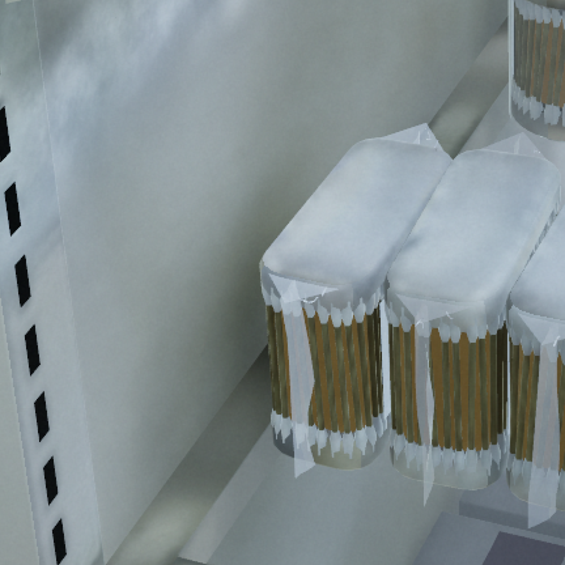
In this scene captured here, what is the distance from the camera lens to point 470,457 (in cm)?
77.6

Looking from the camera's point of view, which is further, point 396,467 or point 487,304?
point 396,467

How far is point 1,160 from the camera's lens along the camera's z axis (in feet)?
2.178

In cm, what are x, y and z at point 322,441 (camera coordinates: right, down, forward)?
(1.3, 5.3, 79.4)

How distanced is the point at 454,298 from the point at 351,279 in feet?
0.116

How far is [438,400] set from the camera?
771 millimetres

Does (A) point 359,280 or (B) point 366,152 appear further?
(B) point 366,152

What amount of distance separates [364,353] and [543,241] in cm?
6.9

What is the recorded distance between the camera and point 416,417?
0.779 m

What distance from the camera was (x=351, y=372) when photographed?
0.776 metres

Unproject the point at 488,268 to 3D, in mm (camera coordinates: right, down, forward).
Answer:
(66, -4, 755)

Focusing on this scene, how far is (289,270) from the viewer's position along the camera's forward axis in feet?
2.504

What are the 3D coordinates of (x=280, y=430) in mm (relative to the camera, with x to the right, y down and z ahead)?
(-1, 50, 802)

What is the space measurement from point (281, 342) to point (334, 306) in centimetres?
2.9

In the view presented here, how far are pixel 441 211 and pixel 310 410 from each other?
0.260ft

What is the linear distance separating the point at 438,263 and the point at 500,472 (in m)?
0.077

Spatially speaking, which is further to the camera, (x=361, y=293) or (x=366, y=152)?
(x=366, y=152)

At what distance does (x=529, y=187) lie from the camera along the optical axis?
793 millimetres

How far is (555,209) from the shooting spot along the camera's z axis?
0.801 meters

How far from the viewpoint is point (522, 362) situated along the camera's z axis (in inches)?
29.45

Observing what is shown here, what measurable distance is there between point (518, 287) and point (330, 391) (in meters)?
0.077
